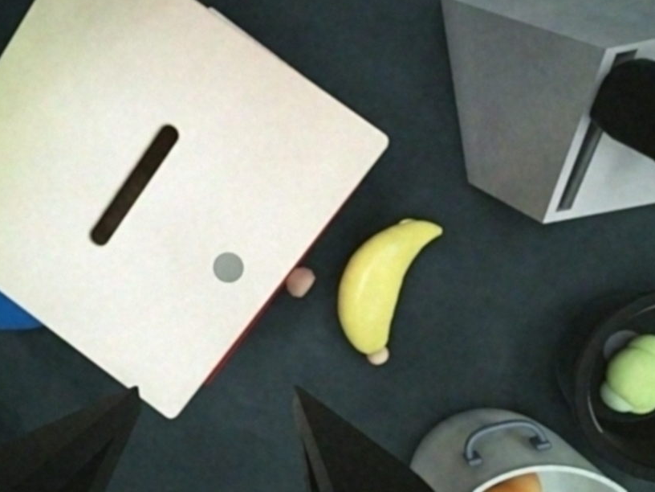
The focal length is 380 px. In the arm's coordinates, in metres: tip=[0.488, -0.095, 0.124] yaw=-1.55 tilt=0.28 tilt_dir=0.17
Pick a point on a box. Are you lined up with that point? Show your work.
Box: pixel (63, 196)
Where the gripper would land: (236, 342)
Error right in the image ≈ -0.072 m
Error up in the image ≈ 0.066 m
Image right, in the arm's axes = (cos(yaw), sin(yaw)) = (cos(-1.55), sin(-1.55)) = (0.021, -1.000)
Image up, in the arm's axes = (-sin(yaw), cos(yaw)) = (1.000, 0.021)
Move = error right · image right + error up · image up = -0.072 · (0.021, -1.000) + 0.066 · (1.000, 0.021) = (0.064, 0.073) m
Goal = tip + move = (0.488, -0.095) + (0.064, 0.073) = (0.552, -0.022) m
Distance to move = √(0.064² + 0.073²) = 0.097 m
Lined up (within 0.02 m)? 0.097 ≥ 0.02, so no
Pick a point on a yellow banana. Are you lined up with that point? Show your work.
Yellow banana: pixel (372, 315)
Where the gripper would land: (236, 342)
Error right in the image ≈ 0.070 m
Error up in the image ≈ -0.002 m
Image right, in the arm's axes = (cos(yaw), sin(yaw)) = (cos(-1.55), sin(-1.55)) = (0.021, -1.000)
Image up, in the arm's axes = (-sin(yaw), cos(yaw)) = (1.000, 0.021)
Move = error right · image right + error up · image up = 0.070 · (0.021, -1.000) + (-0.002) · (1.000, 0.021) = (-0.001, -0.070) m
Goal = tip + move = (0.488, -0.095) + (-0.001, -0.070) = (0.487, -0.165) m
Distance to move = √((-0.001)² + (-0.070)²) = 0.070 m
Lined up (within 0.02 m)? 0.070 ≥ 0.02, so no
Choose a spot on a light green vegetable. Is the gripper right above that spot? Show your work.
Light green vegetable: pixel (637, 388)
Where the gripper would land: (236, 342)
Error right in the image ≈ 0.220 m
Error up in the image ≈ -0.044 m
Image right, in the arm's axes = (cos(yaw), sin(yaw)) = (cos(-1.55), sin(-1.55)) = (0.021, -1.000)
Image up, in the arm's axes = (-sin(yaw), cos(yaw)) = (1.000, 0.021)
Move = error right · image right + error up · image up = 0.220 · (0.021, -1.000) + (-0.044) · (1.000, 0.021) = (-0.039, -0.221) m
Goal = tip + move = (0.488, -0.095) + (-0.039, -0.221) = (0.449, -0.316) m
Distance to move = √((-0.039)² + (-0.221)²) = 0.224 m
Lined up (within 0.02 m)? 0.224 ≥ 0.02, so no
